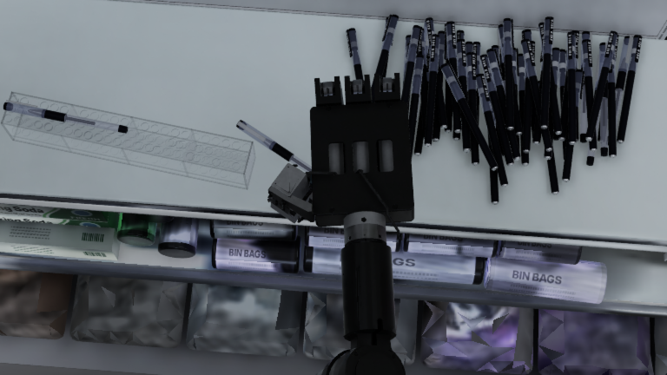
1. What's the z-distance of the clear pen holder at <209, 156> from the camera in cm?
134 cm.
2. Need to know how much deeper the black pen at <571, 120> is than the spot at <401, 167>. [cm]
25 cm.
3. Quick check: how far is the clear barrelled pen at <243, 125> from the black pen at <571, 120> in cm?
40 cm.
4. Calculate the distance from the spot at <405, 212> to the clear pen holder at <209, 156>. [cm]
31 cm.
